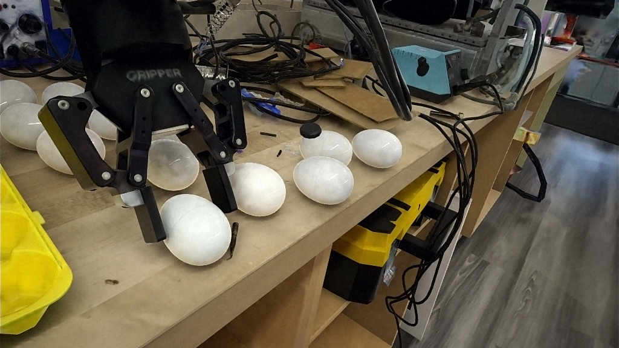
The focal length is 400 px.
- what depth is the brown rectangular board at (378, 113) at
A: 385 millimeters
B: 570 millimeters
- B: 570 millimeters
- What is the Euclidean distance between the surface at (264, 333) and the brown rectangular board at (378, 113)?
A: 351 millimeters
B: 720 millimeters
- A: 351 millimeters
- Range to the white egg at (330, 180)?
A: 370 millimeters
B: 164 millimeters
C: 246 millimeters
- A: 370 millimeters
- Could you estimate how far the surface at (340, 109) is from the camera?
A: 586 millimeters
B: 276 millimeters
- A: 586 millimeters
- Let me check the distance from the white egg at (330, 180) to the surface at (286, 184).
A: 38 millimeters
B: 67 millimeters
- B: 67 millimeters
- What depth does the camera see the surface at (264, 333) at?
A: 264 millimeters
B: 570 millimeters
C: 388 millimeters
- B: 570 millimeters
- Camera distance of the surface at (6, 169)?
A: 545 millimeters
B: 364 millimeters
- B: 364 millimeters
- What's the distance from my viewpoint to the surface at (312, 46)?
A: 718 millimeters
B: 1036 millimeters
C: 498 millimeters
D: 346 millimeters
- B: 1036 millimeters
